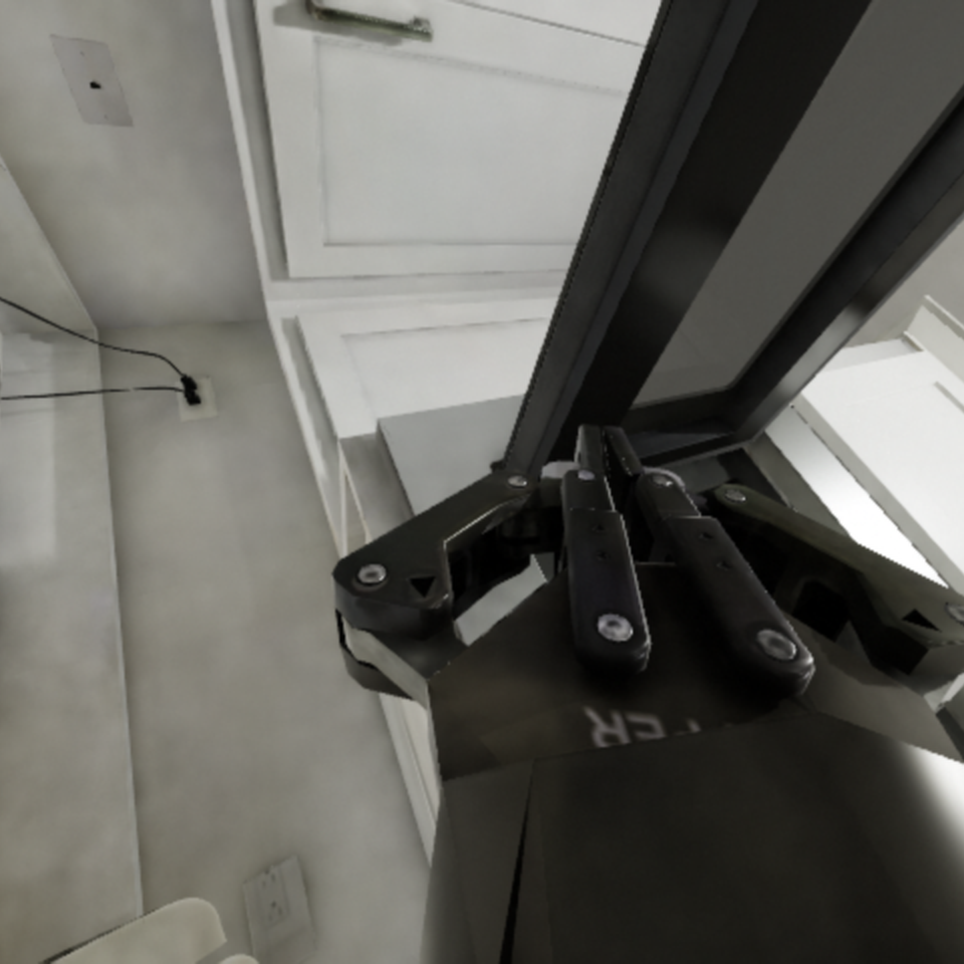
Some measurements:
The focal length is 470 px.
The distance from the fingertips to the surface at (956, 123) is 35.0 centimetres.
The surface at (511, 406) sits 27.3 centimetres from the gripper's fingertips.
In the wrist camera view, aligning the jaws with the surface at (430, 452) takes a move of 10.1 centimetres left and 9.9 centimetres down.
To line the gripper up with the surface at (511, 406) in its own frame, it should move 3.7 centimetres left and 8.6 centimetres down.
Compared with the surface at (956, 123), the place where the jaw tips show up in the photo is lower.
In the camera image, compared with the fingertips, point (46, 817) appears lower.
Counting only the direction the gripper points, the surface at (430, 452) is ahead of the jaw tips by 18.6 centimetres.
